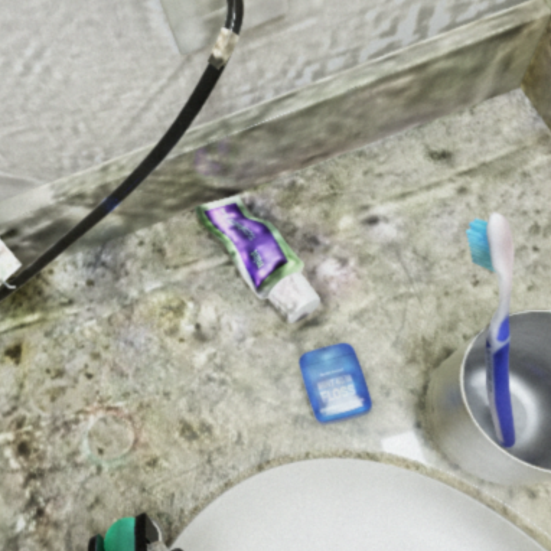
- the blue small container @ 332,381 observed depth: 14.5 inches.
- the spot at pixel 231,121 z distance from camera: 15.3 inches.
- measured depth of the spot at pixel 346,159: 17.9 inches.
- the blue small container @ 332,381 ↔ the spot at pixel 437,267 distance: 4.8 inches.
- the spot at pixel 437,267 distance from viewpoint: 16.1 inches.
- closer: the spot at pixel 113,299 or the spot at pixel 378,28: The spot at pixel 378,28.
- viewer distance to the spot at pixel 362,294: 16.0 inches.
- the spot at pixel 416,189 camera distance: 17.2 inches.
